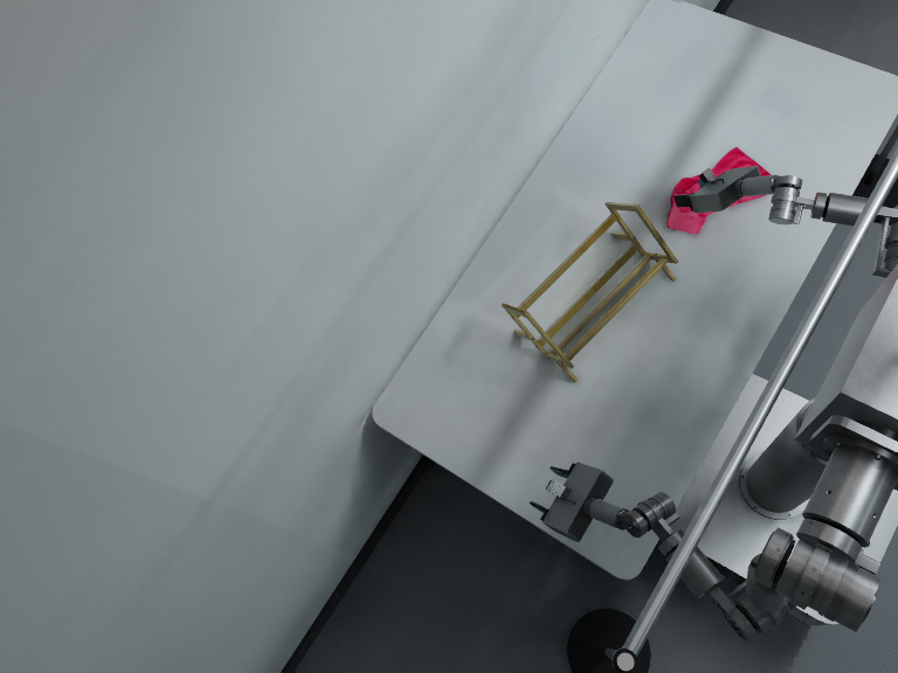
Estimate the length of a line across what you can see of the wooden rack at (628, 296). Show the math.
Physical size ~ 42.7 cm
Edges: (535, 347), (654, 228)
Size in the image = sqrt((654 - 535)**2 + (347 - 228)**2) = 168 px
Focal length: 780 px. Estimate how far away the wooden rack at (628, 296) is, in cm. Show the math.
Depth = focal length * physical size / size in the image = 780 * 42.7 / 168 = 198.2 cm
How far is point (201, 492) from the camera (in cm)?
159.3
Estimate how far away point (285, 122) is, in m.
1.265
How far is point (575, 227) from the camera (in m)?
2.216
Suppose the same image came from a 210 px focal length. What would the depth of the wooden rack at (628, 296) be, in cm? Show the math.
Depth = focal length * physical size / size in the image = 210 * 42.7 / 168 = 53.4 cm
